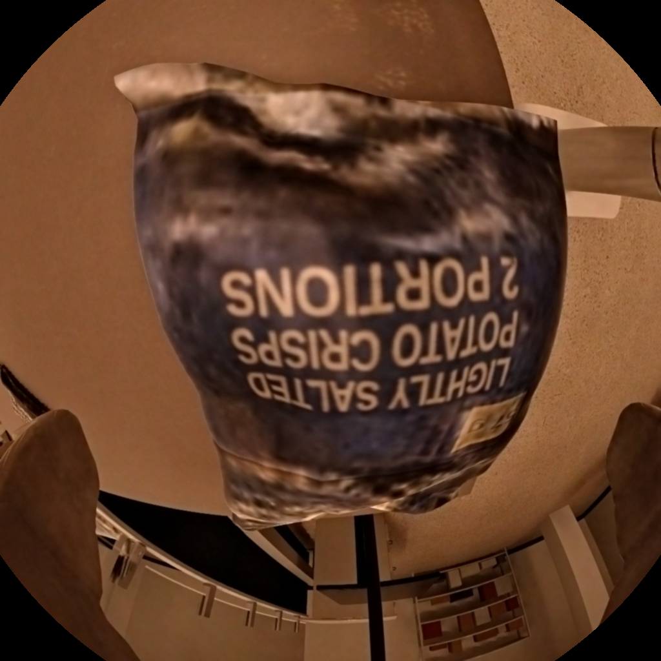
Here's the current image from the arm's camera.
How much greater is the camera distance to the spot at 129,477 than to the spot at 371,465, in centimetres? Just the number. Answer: 10.6
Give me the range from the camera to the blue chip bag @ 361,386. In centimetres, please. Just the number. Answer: 5.3
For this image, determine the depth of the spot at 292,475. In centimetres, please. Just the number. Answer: 7.0
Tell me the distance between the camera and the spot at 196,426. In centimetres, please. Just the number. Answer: 13.3
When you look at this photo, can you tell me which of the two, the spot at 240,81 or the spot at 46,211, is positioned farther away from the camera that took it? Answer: spot at 46,211
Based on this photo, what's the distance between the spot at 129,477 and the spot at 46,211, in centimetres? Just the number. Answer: 21.5
